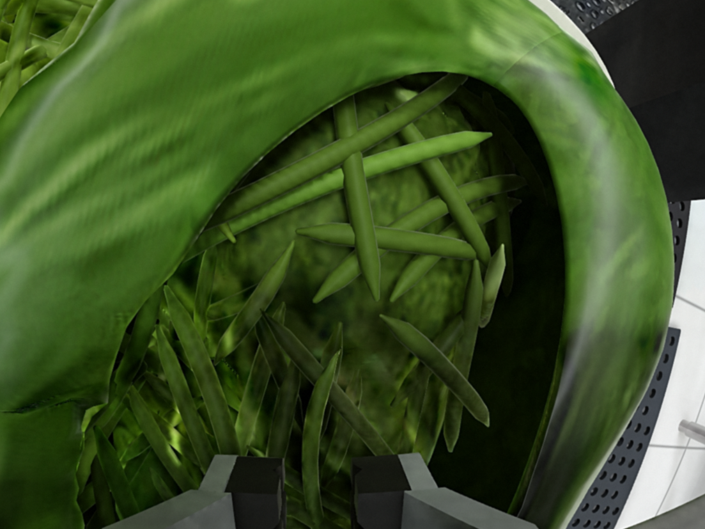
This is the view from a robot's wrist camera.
> How far is pixel (x=496, y=445) from me, looking through this camera? (Unit: cm) A rough figure will do.
Approx. 12 cm
> From the camera's viewpoint, is the untrimmed green bean at (x=316, y=428) closer in than pixel (x=528, y=148)? (yes/no)
Yes
> distance from camera to pixel (x=408, y=242)? (Unit: cm) A rough figure will do.
Approx. 9 cm
> Can you tell if pixel (x=312, y=251) is more than 20 cm away from the camera? (yes/no)
No
